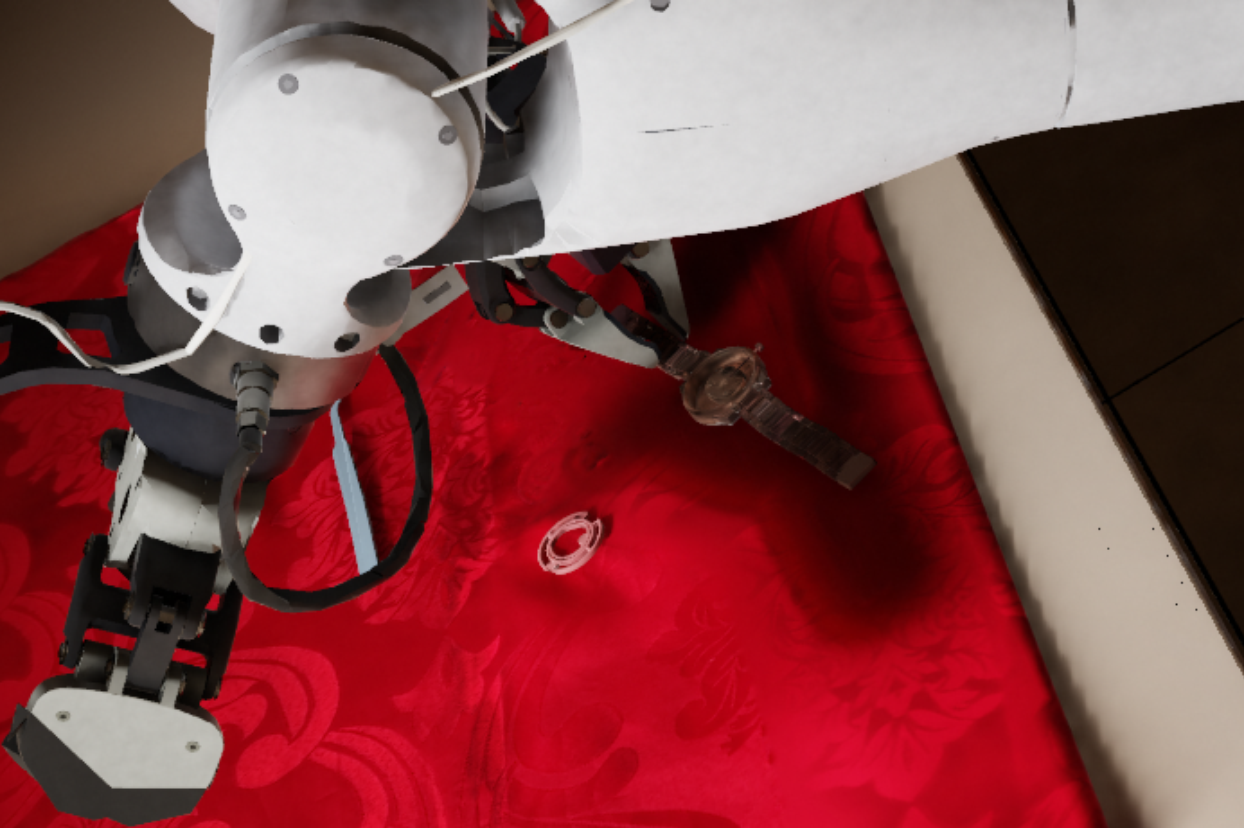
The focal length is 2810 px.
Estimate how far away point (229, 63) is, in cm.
74.3
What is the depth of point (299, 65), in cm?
72.6
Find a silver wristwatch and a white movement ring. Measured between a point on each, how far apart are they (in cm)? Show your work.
Silver wristwatch: at (759, 414), depth ≈ 113.0 cm
White movement ring: at (570, 559), depth ≈ 113.7 cm
Difference in the image plane ≈ 9.6 cm
Depth difference = 113.7 - 113.0 = 0.7 cm
Distance = sqrt(difference in the image plane^2 + depth difference^2) = sqrt(9.6^2 + 0.7^2) = 9.6 cm
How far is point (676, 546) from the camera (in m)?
1.11
